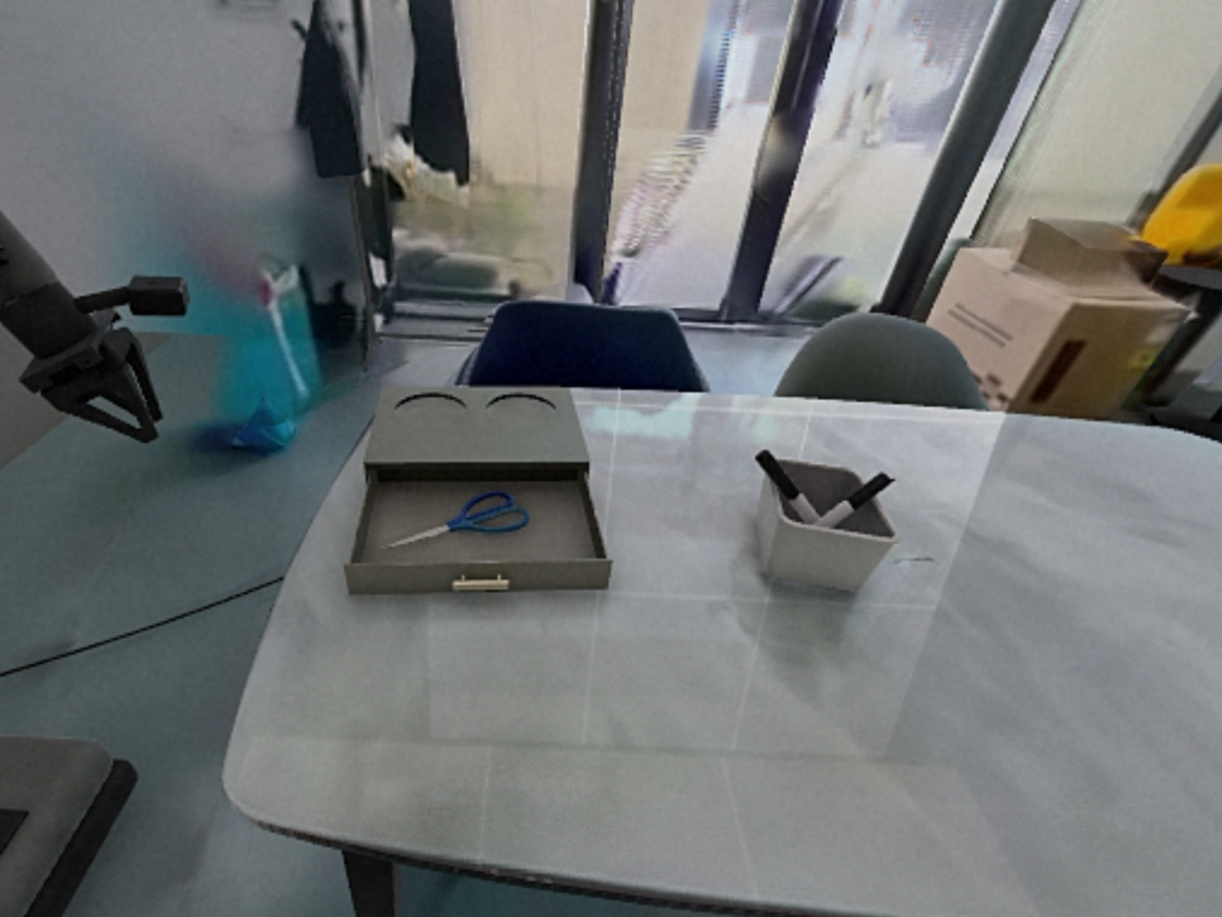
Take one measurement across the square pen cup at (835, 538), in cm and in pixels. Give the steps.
True size ≈ 11.8 cm
Edge pixels: (758, 523), (889, 549)
Size in pixels = sqrt((889 - 758)^2 + (549 - 523)^2) = 134 px
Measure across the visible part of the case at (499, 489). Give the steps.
True size ≈ 24.2 cm
Edge pixels: (366, 489), (588, 489)
Size in pixels = 588 - 366 = 222 px
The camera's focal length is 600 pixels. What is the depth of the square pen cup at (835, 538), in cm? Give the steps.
Depth = focal length * true size / size in pixels = 600 * 11.8 / 134 = 52.8 cm
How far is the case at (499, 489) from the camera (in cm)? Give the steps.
Depth = focal length * true size / size in pixels = 600 * 24.2 / 222 = 65.4 cm
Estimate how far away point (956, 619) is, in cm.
54.4
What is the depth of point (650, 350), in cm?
91.1
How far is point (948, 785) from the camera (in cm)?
41.8
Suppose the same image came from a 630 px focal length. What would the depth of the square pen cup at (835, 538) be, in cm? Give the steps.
Depth = focal length * true size / size in pixels = 630 * 11.8 / 134 = 55.5 cm
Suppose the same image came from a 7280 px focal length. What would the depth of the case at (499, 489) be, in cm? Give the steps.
Depth = focal length * true size / size in pixels = 7280 * 24.2 / 222 = 793.6 cm
